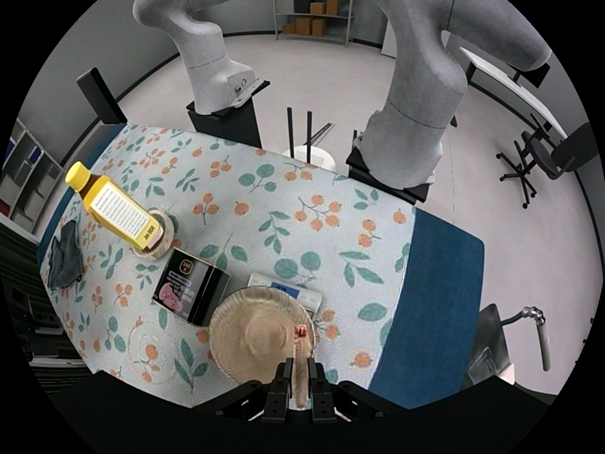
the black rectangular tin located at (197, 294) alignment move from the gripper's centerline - Left: 13.0 centimetres; up: 5.1 centimetres.
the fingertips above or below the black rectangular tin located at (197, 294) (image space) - Below.
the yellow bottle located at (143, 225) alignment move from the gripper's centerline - Left: 24.1 centimetres; up: 13.9 centimetres.
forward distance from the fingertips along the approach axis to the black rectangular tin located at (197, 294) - 6.9 centimetres.
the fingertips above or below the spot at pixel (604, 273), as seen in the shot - Below.
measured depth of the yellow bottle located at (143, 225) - 25.9 centimetres.
